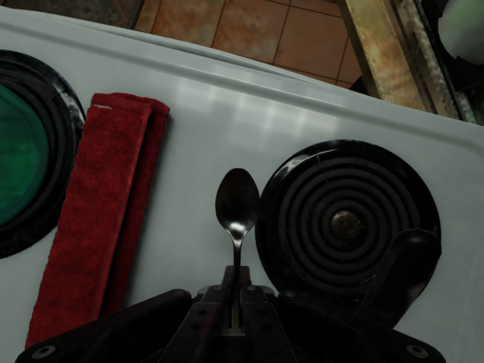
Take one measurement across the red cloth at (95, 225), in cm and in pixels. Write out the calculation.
Actual size ≈ 7.8 cm
Opposite edges: (59, 216), (138, 237)
Size in the image = sqrt((138 - 59)^2 + (237 - 216)^2) = 82 px
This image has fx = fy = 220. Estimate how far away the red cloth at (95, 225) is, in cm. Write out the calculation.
Distance = focal length * actual size / size in the image = 220 * 7.8 / 82 = 20.9 cm
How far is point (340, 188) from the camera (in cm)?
25.4
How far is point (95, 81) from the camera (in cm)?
25.2
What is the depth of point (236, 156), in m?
0.24
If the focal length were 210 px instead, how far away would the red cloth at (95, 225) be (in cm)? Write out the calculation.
Distance = focal length * actual size / size in the image = 210 * 7.8 / 82 = 20.0 cm
